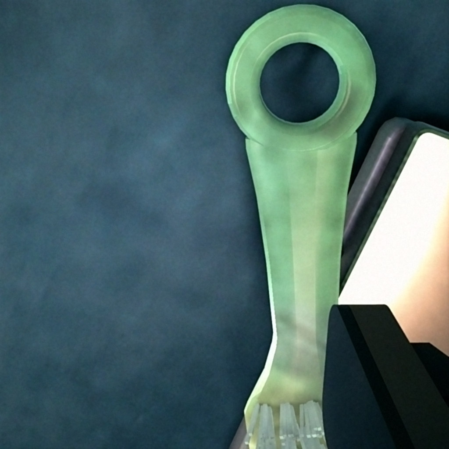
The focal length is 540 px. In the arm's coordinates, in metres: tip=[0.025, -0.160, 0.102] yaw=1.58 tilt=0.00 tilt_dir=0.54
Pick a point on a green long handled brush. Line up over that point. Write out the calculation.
Green long handled brush: pixel (290, 381)
Where the gripper would land: (186, 195)
Offset right in the picture ~ 0.028 m
Offset up in the picture ~ -0.043 m
Picture right, in the arm's axes = (cos(yaw), sin(yaw)) = (cos(1.58), sin(1.58)) = (-0.009, 1.000)
Picture up, in the arm's axes = (-sin(yaw), cos(yaw)) = (-1.000, -0.009)
Move = offset right * picture right + offset up * picture up = 0.028 * (-0.009, 1.000) + (-0.043) * (-1.000, -0.009) = (0.043, 0.028) m
Goal = tip + move = (0.025, -0.160) + (0.043, 0.028) = (0.068, -0.132) m
Distance to move = sqrt(0.043**2 + 0.028**2) = 0.051 m
Lined up before moving (within 0.02 m)? 0.051 >= 0.02, so no
